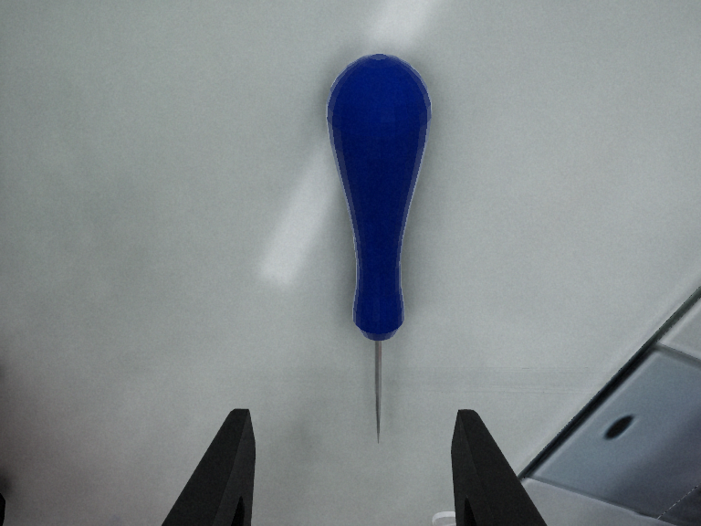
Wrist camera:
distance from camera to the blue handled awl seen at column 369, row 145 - 119 mm
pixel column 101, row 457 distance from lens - 202 mm
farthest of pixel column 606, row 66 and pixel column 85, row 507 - pixel column 85, row 507
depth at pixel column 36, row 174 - 145 mm
